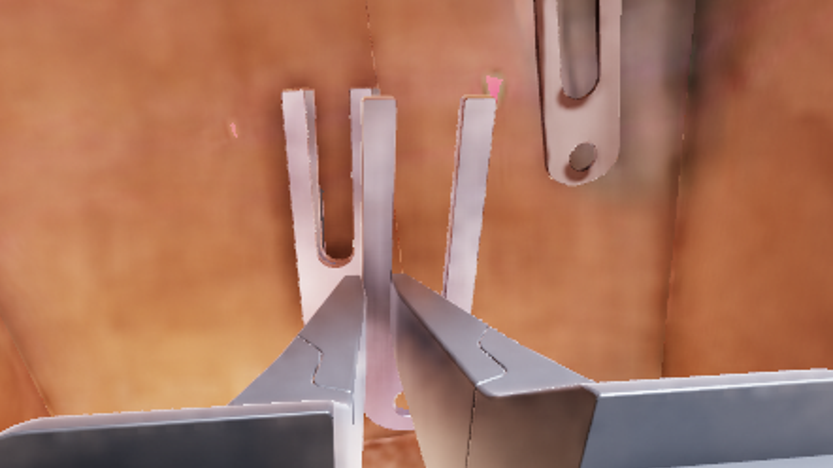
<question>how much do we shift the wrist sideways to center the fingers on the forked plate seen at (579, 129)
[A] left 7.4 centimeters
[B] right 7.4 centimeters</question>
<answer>[B]</answer>
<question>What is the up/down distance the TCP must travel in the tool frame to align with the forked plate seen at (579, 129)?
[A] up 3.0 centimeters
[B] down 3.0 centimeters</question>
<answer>[A]</answer>
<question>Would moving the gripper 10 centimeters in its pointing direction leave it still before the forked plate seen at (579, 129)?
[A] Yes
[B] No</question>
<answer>[B]</answer>
